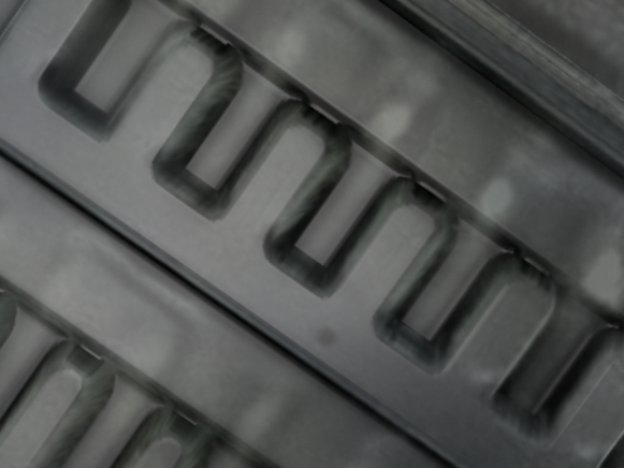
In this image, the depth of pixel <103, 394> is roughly 18.2 centimetres.
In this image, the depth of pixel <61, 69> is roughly 17.7 centimetres.
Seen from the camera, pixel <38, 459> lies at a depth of 17.8 centimetres.
